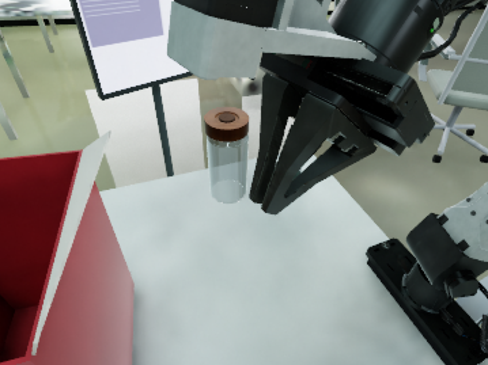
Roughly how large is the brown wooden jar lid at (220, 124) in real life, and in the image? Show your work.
True span ~ 7.6 cm
Edge pixels: (203, 124), (248, 124)
Span in the image = 248 - 203 = 45 px
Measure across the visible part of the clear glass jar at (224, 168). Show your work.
True span ~ 7.2 cm
Edge pixels: (208, 168), (247, 168)
Span in the image = 247 - 208 = 39 px
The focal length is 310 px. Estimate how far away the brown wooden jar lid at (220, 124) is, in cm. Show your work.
Depth = focal length * true span / span in the image = 310 * 7.6 / 45 = 52.4 cm
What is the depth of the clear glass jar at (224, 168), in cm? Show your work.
Depth = focal length * true span / span in the image = 310 * 7.2 / 39 = 57.2 cm
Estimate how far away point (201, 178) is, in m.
0.68
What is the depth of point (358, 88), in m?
0.15
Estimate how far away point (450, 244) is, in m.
0.36
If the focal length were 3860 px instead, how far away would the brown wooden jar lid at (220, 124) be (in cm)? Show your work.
Depth = focal length * true span / span in the image = 3860 * 7.6 / 45 = 651.9 cm
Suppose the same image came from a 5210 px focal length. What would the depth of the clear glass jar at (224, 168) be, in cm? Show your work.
Depth = focal length * true span / span in the image = 5210 * 7.2 / 39 = 961.8 cm
